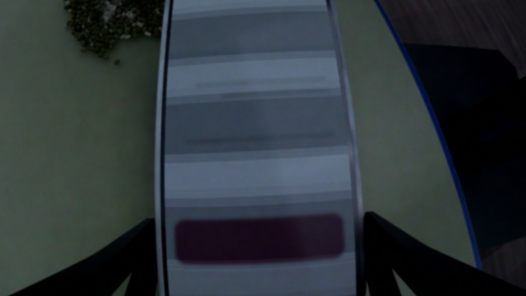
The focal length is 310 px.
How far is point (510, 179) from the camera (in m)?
0.687
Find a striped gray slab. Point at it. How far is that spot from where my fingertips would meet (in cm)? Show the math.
Where the fingertips would meet: pixel (260, 230), depth ≈ 10.8 cm
Striped gray slab: pixel (252, 250), depth ≈ 10.2 cm
Forward = object depth − fingertip depth = 10.2 − 10.8 = -0.6 cm
Right of the fingertips ≈ -0.3 cm
Down from the fingertips ≈ 0.5 cm
Distance = √(forward² + right² + down²) = √((-0.6)² + (-0.3)² + 0.5²) = 0.8 cm
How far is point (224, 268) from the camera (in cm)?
10.0
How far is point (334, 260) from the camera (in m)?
0.100
